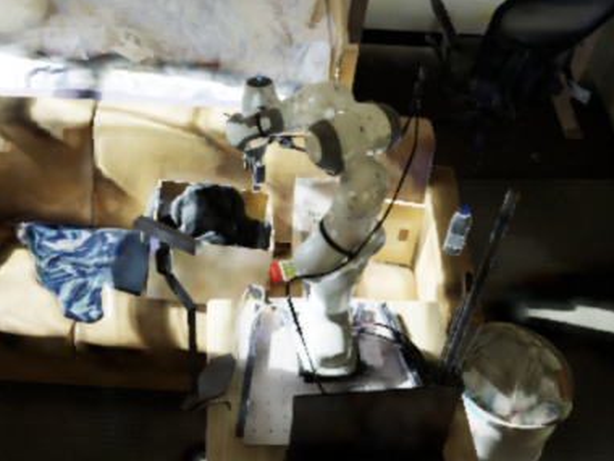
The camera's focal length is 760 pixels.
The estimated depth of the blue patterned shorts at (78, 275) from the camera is 2.54m.
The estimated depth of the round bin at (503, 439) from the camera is 2.54m.
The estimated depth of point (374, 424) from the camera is 1.70m.
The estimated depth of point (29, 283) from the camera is 2.47m.
